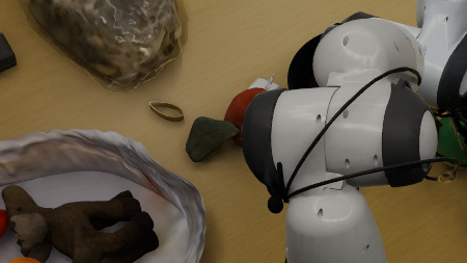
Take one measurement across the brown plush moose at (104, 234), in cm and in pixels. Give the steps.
Real span ≈ 19.3 cm
Endpoints: (12, 230), (157, 237)
Span in pixels = sqrt((157 - 12)^2 + (237 - 230)^2) = 145 px
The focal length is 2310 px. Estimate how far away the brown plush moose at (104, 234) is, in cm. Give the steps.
Distance from the camera = focal length * real span / span in pixels = 2310 * 19.3 / 145 = 307.5 cm
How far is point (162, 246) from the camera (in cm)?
316.8
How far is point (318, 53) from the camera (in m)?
2.617
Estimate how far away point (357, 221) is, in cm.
252.3
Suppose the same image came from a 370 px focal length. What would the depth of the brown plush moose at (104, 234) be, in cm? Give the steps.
Distance from the camera = focal length * real span / span in pixels = 370 * 19.3 / 145 = 49.2 cm
